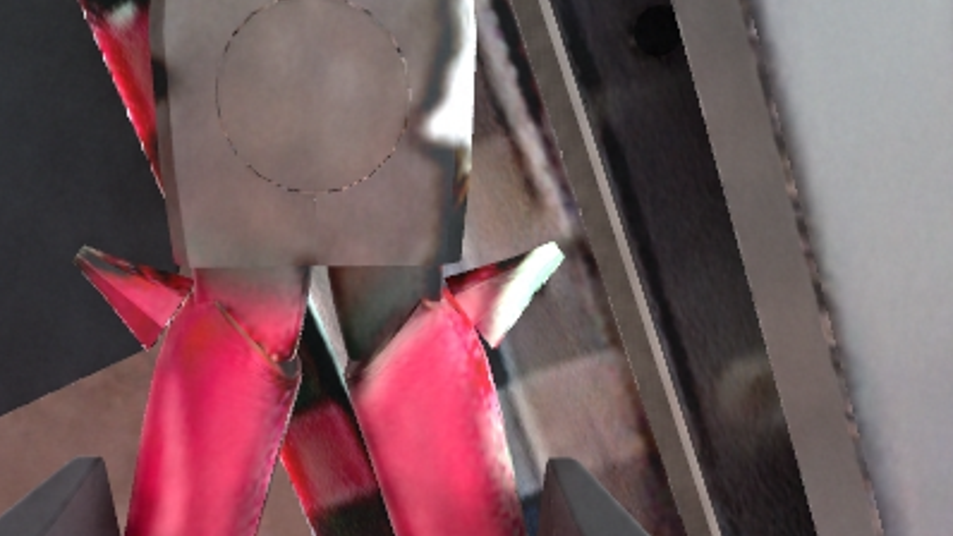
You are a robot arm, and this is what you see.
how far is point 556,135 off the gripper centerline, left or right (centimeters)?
5 centimeters right
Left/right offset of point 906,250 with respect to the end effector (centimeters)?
8 centimeters right
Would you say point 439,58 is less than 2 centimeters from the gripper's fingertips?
No
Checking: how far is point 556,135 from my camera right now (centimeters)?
24 centimeters
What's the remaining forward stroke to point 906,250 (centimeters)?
4 centimeters
